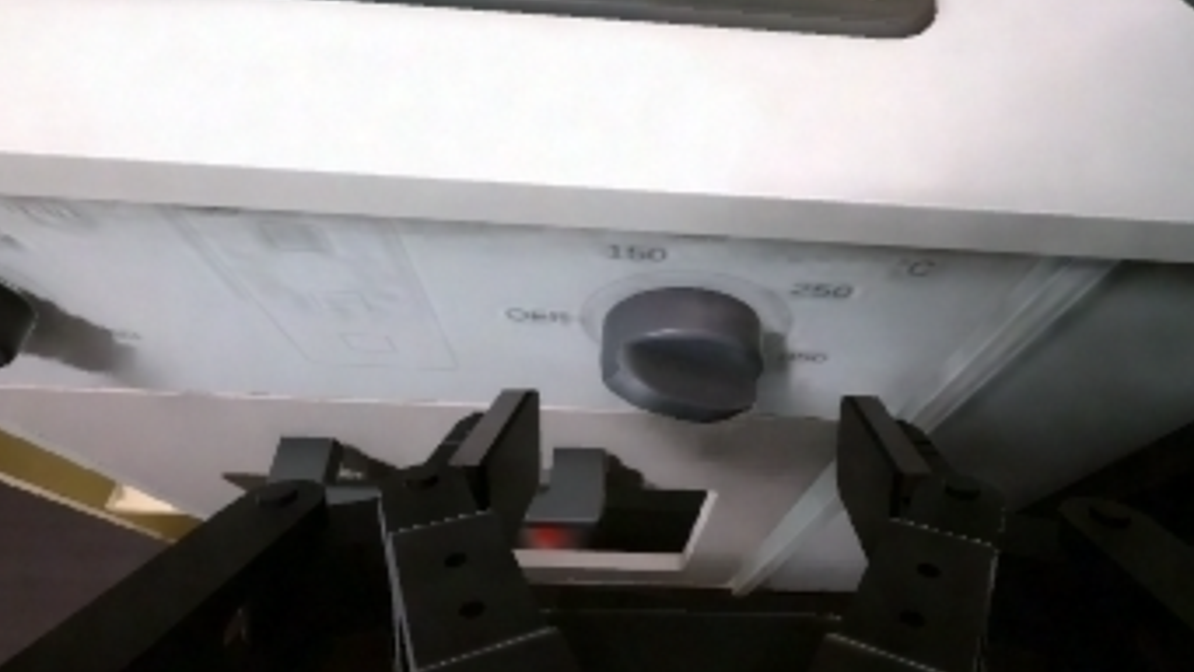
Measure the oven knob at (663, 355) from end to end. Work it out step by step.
Physical size ≈ 3.7 cm
Endpoints: (599, 355), (762, 355)
Size in pixels = 762 − 599 = 163 px
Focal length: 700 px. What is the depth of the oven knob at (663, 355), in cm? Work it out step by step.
Depth = focal length × physical size / size in pixels = 700 × 3.7 / 163 = 15.9 cm
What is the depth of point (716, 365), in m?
0.165
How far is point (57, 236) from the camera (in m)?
0.147
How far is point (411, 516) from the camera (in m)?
0.095
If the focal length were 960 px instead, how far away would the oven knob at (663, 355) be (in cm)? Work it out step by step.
Depth = focal length × physical size / size in pixels = 960 × 3.7 / 163 = 21.8 cm
